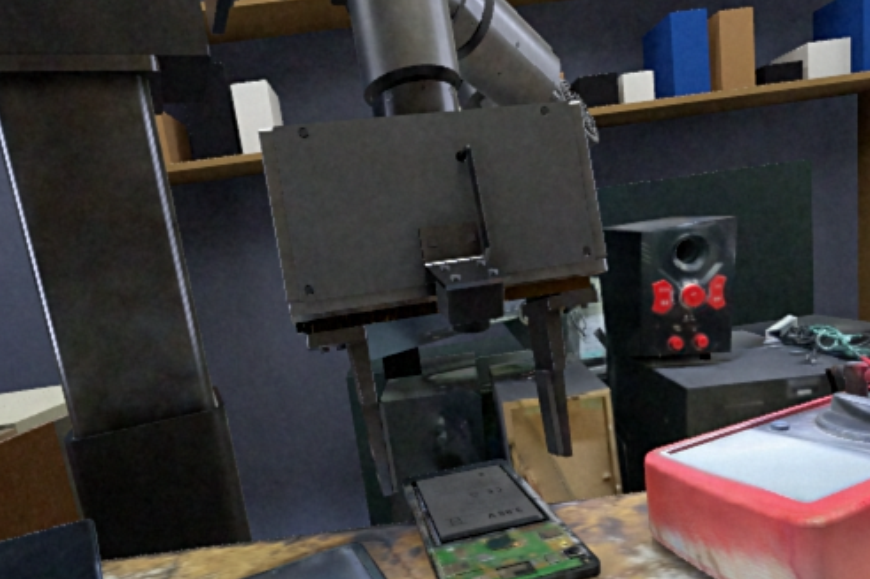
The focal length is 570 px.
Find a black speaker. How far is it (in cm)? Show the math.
Position in the image: (654, 261)
Opposite edges: (664, 355), (669, 217)
Span in the image = √((669 - 664)² + (355 - 217)²) = 138 px
Actual span ≈ 23.3 cm
Distance from the camera = focal length · actual span / span in the image = 570 · 23.3 / 138 = 96.2 cm
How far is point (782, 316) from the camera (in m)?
1.533
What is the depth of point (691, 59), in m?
1.528
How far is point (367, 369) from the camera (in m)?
0.261
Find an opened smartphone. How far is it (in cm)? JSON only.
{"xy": [528, 549], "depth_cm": 27.8}
